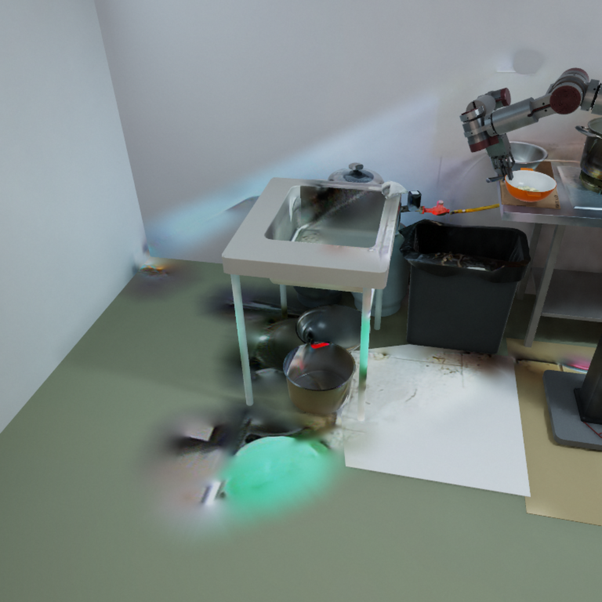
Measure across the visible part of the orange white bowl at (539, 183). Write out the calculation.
Physical span ≈ 19.5 cm
Edges: (506, 175), (549, 194)
Span in the image = √((549 - 506)² + (194 - 175)²) = 47 px
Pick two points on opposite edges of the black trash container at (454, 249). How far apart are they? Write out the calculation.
Physical span ≈ 56.1 cm
Edges: (401, 244), (530, 258)
Span in the image = √((530 - 401)² + (258 - 244)²) = 130 px
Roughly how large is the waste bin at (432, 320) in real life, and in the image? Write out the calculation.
Physical span ≈ 46.1 cm
Edges: (408, 303), (507, 319)
Span in the image = √((507 - 408)² + (319 - 303)²) = 100 px
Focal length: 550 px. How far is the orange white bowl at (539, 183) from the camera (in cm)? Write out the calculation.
Depth = focal length · physical span / span in the image = 550 · 19.5 / 47 = 228.2 cm
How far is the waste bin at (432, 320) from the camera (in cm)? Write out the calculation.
Depth = focal length · physical span / span in the image = 550 · 46.1 / 100 = 253.6 cm
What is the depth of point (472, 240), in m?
2.67
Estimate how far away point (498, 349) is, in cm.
270.8
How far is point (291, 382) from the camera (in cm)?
237.6
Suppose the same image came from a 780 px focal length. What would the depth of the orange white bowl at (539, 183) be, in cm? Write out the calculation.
Depth = focal length · physical span / span in the image = 780 · 19.5 / 47 = 323.6 cm
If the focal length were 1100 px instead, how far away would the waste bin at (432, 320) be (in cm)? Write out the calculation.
Depth = focal length · physical span / span in the image = 1100 · 46.1 / 100 = 507.1 cm
